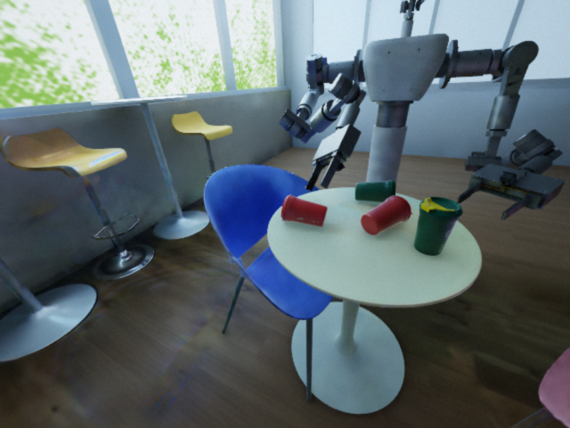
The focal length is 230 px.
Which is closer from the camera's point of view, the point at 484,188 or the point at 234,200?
the point at 484,188

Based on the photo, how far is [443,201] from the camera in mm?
569

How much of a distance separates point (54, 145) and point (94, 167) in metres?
0.384

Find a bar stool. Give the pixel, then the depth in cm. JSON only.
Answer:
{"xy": [50, 158], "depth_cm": 130.4}

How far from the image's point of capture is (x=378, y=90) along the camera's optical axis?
3.368 ft

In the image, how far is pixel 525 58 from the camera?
0.820 m

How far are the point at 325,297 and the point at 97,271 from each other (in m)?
1.641

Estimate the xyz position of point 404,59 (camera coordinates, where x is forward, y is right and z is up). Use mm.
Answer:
(939, 493, 637)

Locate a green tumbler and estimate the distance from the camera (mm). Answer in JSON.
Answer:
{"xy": [432, 243], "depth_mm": 565}

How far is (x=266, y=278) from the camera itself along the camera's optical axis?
0.900 m

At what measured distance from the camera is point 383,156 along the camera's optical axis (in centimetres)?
116.7

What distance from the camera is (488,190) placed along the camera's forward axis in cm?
64.6

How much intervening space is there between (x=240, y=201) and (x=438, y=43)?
1009 millimetres

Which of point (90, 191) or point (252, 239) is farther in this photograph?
point (90, 191)

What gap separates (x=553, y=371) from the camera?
0.601 metres

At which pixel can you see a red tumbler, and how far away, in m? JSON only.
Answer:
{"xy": [297, 211], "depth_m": 0.702}

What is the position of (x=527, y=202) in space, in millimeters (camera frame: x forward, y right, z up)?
(572, 609, 28)

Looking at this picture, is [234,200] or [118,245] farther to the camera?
[118,245]

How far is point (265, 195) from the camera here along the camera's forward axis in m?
1.097

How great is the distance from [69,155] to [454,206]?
6.286ft
